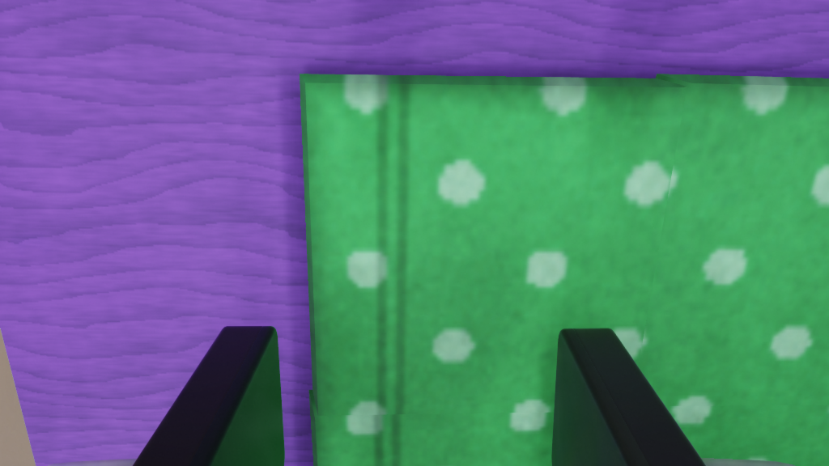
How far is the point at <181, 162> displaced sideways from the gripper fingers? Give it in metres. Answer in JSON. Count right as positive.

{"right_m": -0.045}

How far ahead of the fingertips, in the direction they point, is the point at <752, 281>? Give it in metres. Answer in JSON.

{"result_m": 0.049}

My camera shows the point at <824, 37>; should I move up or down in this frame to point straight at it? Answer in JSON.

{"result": "up"}

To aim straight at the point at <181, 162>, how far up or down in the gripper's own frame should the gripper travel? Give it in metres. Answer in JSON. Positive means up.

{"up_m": 0.025}

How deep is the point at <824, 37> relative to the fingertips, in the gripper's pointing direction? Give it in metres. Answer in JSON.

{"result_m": 0.047}

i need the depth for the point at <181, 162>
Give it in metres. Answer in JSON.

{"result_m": 0.137}

